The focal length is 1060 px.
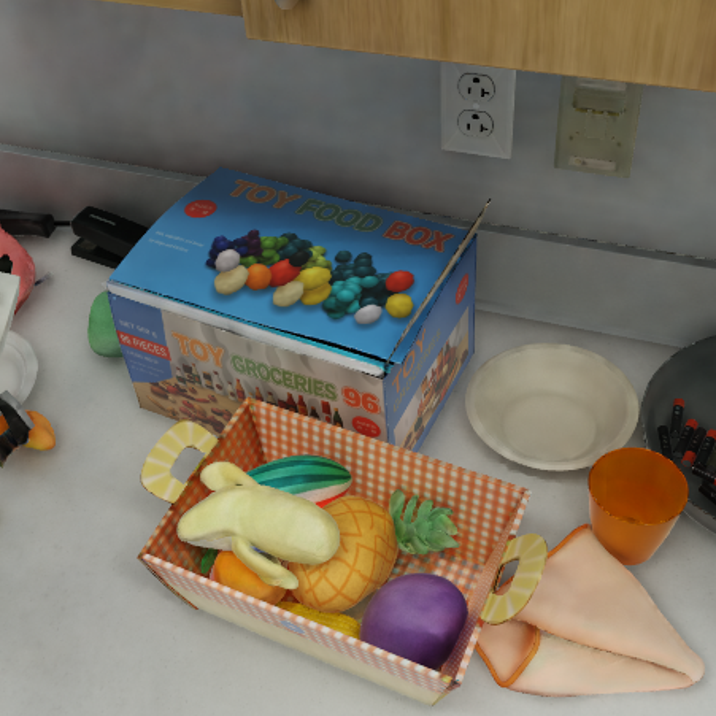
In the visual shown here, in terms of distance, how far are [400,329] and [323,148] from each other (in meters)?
0.294

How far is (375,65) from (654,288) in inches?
13.83

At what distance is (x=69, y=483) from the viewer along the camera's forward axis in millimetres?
1010

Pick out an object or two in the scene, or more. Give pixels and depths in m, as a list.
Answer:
- peach cloth (597, 607): 0.863 m
- cream bowl (586, 405): 1.036 m
- orange cup (623, 500): 0.936 m

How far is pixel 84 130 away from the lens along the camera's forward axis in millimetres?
1180

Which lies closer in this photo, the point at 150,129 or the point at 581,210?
the point at 581,210

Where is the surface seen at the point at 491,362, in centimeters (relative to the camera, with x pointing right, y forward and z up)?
(13.0, 103.4, -0.5)

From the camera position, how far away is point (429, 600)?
2.653 feet

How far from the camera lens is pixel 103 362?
1120 mm

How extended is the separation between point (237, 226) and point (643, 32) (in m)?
0.539

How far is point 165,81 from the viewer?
109.1 centimetres

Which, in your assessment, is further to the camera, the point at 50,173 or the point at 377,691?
the point at 50,173

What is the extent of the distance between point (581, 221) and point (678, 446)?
0.237m

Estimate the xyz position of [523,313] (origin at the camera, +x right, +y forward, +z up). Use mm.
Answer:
(176, 1133, 48)

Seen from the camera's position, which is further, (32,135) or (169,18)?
(32,135)

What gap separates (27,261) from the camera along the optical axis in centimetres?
116.6

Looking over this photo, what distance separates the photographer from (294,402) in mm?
935

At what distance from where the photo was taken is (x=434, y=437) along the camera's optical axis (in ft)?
3.359
